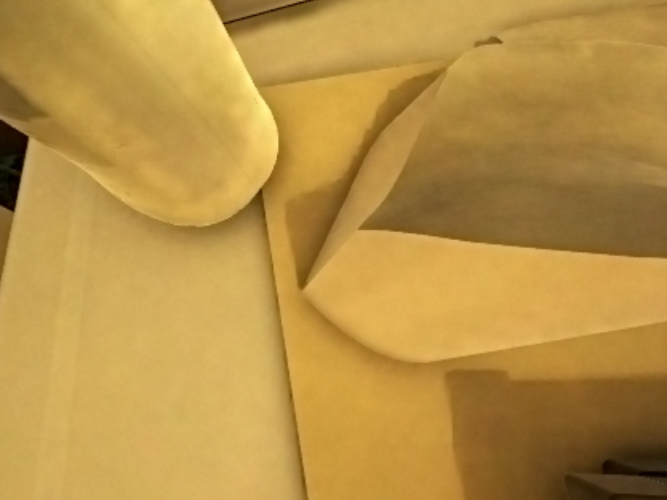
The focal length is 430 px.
What distance is the point at (459, 494) from the camera at (cm)? No need to be exact.
Answer: 15 cm
Between the point at (208, 197) and the point at (440, 229), how far is it (cm)? No need to be exact.
Answer: 11 cm
What's the camera depth reading for the point at (403, 452) (cm)? No need to be exact.
Answer: 15 cm
Which is nearest the camera out of the point at (440, 253) and the point at (328, 272)?
Answer: The point at (440, 253)
Tell me the distance from the camera to the point at (443, 309). Measure in cm. No need to be exact.
Answer: 9 cm
Compare the depth of the point at (440, 229) and the point at (208, 197); which is closer to the camera?
Answer: The point at (440, 229)
